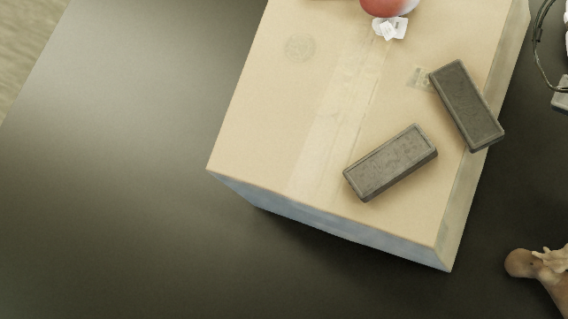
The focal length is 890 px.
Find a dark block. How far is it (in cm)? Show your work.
Pixel: (390, 163)
Edges: (352, 188), (428, 137)
Size in the image = sqrt((428 - 352)**2 + (188 - 137)**2) = 92 px
True size ~ 12.6 cm
Distance from the camera = focal length * true size / size in the image = 890 * 12.6 / 92 = 121.9 cm
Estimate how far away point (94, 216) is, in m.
1.70
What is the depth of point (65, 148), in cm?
177.4
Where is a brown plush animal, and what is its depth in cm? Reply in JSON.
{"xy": [562, 288], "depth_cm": 133.0}
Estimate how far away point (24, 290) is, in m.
1.70
